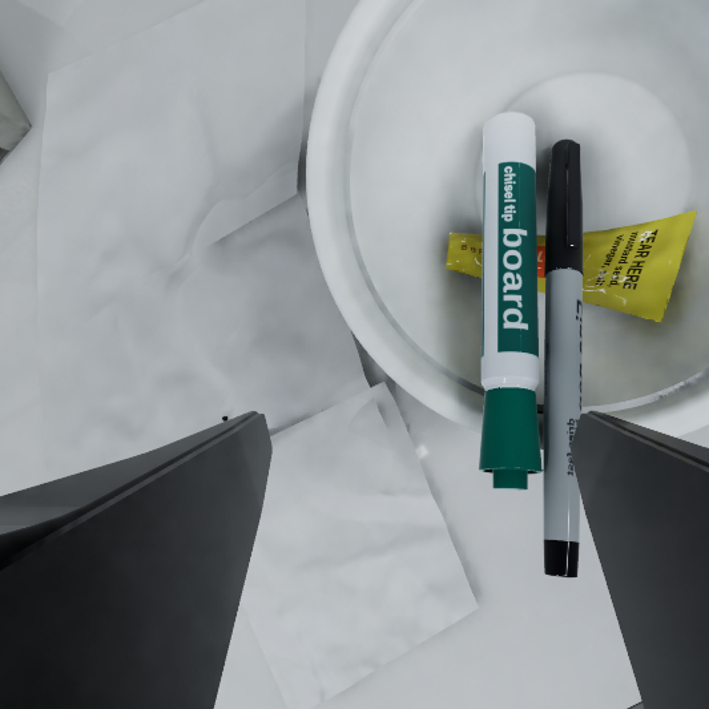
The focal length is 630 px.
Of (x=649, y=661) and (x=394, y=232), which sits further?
(x=394, y=232)

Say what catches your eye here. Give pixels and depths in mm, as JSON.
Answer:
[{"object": "green marker", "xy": [510, 245], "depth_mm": 189}, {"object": "gray black pen", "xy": [566, 514], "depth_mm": 169}, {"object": "yellow packet", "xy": [644, 261], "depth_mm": 204}]

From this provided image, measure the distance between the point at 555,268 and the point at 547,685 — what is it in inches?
7.02

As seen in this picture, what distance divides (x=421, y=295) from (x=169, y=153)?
19.3 cm

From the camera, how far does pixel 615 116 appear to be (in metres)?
0.200

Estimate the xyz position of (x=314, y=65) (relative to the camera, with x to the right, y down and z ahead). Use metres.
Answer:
(-0.019, -0.142, 0.311)

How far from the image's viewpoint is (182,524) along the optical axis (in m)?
0.078

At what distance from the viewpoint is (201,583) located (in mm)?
86

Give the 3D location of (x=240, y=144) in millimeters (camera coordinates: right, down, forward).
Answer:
(-58, -108, 328)

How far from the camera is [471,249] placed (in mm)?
225

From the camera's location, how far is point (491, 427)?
0.584 ft

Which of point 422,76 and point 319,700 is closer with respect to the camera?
point 422,76

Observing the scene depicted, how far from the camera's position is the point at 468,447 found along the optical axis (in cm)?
27.4

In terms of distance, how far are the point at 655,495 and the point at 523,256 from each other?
0.117 m

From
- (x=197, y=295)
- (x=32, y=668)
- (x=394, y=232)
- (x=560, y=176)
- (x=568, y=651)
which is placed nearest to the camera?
(x=32, y=668)

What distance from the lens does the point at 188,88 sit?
0.342 metres

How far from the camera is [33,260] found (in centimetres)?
39.1

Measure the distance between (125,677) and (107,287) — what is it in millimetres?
329
